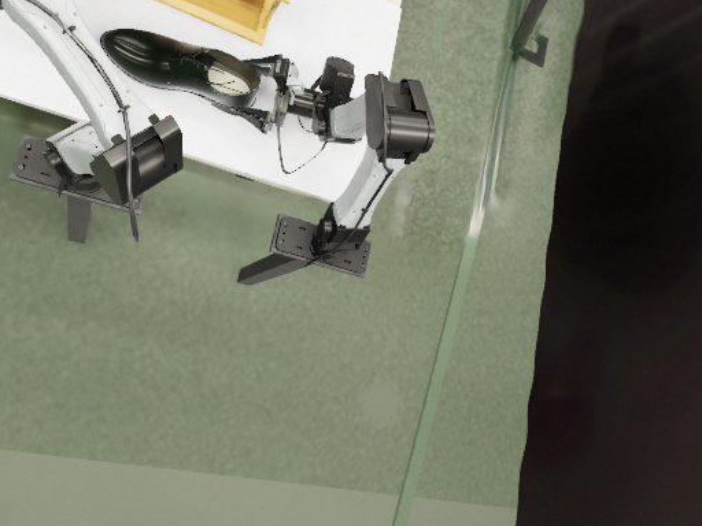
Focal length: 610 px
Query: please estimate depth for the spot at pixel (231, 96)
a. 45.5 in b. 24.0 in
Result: a
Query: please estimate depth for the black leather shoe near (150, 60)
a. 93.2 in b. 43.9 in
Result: b
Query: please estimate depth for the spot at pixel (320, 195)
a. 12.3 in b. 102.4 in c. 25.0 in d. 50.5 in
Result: d
